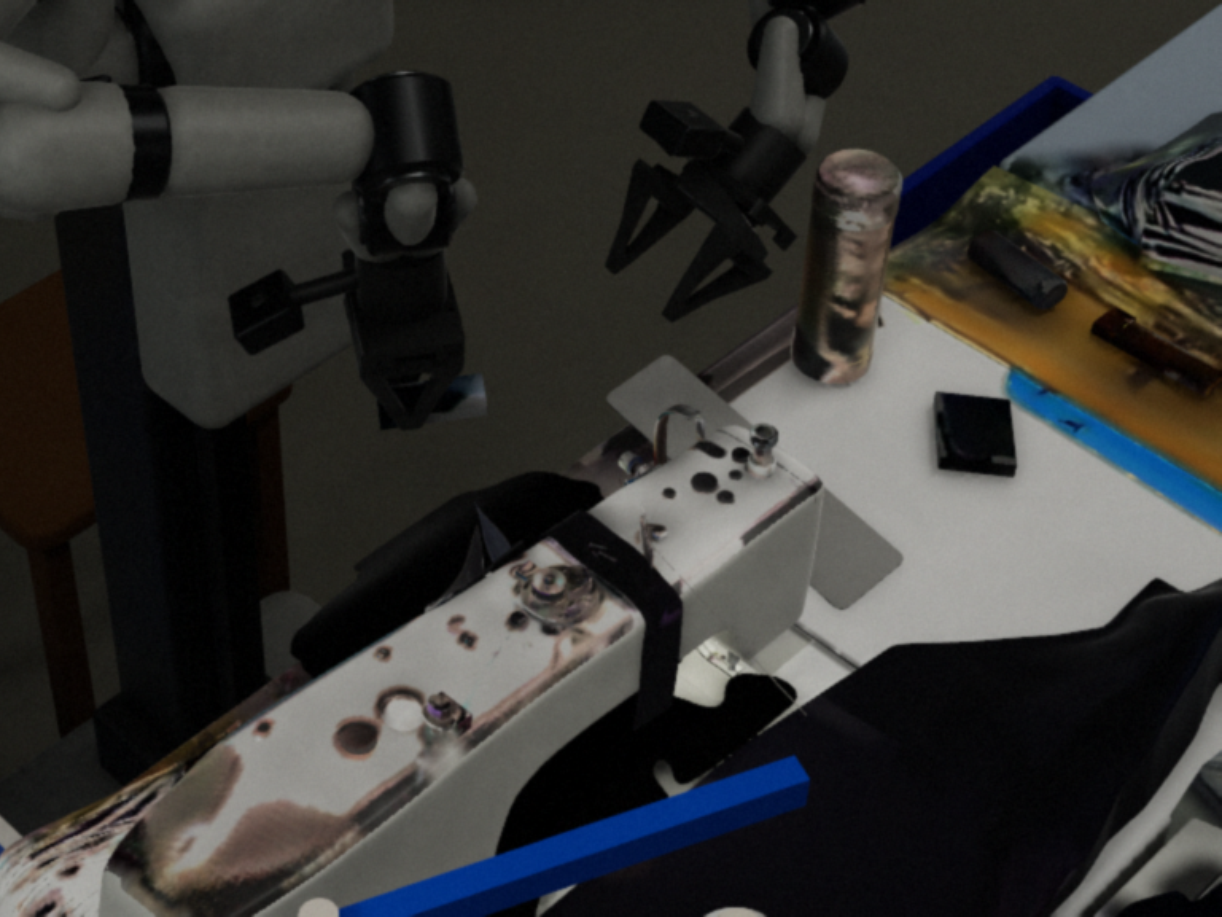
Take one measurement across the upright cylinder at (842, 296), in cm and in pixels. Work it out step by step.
True size ≈ 6.2 cm
Opposite edges: (800, 290), (879, 303)
Apparent size = √((879 - 800)² + (303 - 290)²) = 80 px
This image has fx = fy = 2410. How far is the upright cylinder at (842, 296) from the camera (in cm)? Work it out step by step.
Depth = focal length · true size / apparent size = 2410 · 6.2 / 80 = 186.8 cm
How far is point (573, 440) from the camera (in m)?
2.981
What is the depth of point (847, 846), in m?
1.613
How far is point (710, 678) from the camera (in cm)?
173.3
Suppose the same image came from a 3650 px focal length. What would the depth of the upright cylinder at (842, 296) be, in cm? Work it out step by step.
Depth = focal length · true size / apparent size = 3650 · 6.2 / 80 = 282.9 cm
